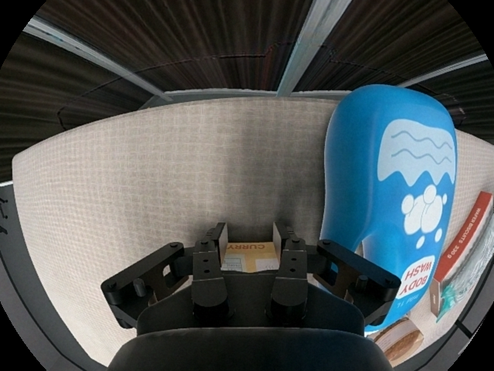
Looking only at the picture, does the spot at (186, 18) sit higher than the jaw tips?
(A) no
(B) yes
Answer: (B)
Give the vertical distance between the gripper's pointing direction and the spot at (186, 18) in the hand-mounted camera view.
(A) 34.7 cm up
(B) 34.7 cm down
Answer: (A)
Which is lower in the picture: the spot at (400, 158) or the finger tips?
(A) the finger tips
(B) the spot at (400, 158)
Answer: (A)
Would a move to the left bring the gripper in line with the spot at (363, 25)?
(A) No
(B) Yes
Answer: (A)
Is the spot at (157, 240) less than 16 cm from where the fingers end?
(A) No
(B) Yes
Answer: (B)
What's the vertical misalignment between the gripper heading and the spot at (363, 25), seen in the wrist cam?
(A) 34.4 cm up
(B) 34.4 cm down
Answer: (A)
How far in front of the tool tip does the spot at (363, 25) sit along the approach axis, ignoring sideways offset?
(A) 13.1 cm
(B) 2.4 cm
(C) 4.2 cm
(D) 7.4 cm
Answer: (A)
